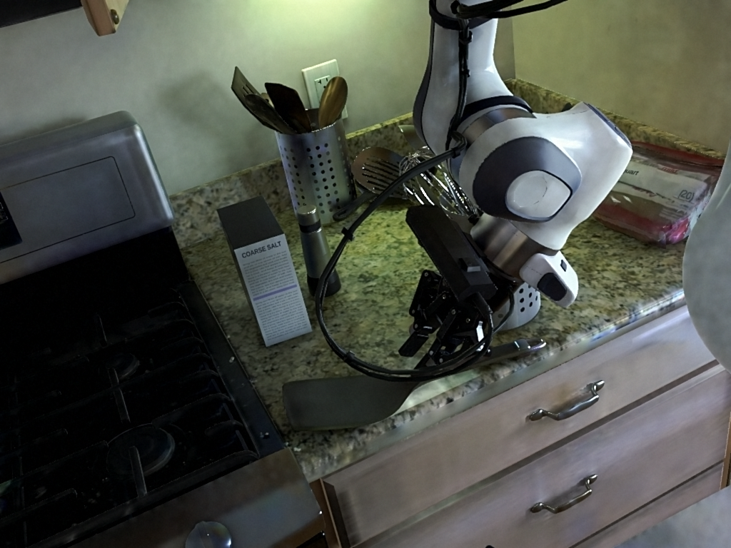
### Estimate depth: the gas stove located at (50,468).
Approx. 86.6 cm

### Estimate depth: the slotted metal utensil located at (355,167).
Approx. 91.0 cm

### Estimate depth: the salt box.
Approx. 95.8 cm

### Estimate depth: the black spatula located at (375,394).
Approx. 90.8 cm

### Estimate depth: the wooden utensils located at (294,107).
Approx. 117.1 cm

